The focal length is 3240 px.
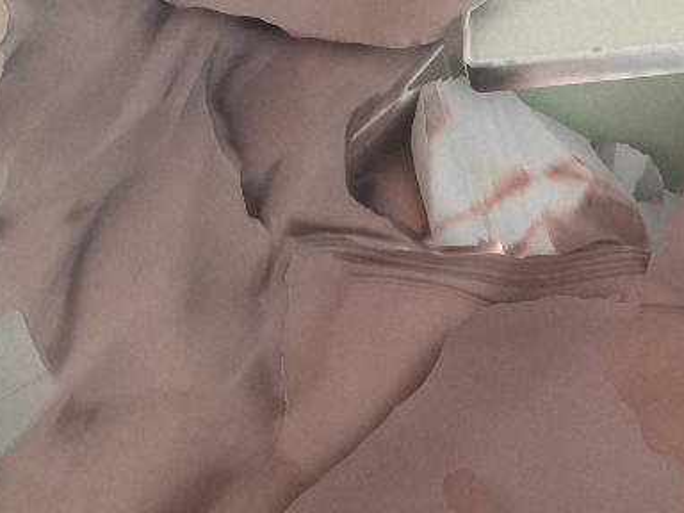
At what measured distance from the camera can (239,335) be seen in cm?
112.0

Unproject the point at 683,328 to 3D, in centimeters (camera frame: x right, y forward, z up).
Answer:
(11.7, 111.3, -2.5)

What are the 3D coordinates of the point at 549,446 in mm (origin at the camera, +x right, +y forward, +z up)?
(69, 1079, -63)

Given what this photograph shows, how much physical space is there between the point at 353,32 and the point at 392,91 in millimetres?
38

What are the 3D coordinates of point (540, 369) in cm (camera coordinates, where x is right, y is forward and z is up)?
(6.7, 109.4, -3.8)

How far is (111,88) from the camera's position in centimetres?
108.4

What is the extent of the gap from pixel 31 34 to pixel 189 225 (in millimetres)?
92

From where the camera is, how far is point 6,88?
108.3 cm

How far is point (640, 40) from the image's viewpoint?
43.17 inches

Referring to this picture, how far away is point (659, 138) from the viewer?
1158mm

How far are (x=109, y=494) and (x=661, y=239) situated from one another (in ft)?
0.69

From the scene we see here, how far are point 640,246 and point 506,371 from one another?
89mm

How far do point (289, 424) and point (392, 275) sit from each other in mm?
64

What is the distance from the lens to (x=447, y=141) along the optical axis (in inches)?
44.55

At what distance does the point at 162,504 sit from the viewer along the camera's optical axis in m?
1.11

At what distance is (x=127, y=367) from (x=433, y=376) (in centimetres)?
10.5

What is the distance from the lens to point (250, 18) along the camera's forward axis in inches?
43.53

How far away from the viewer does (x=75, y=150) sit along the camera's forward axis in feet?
3.57
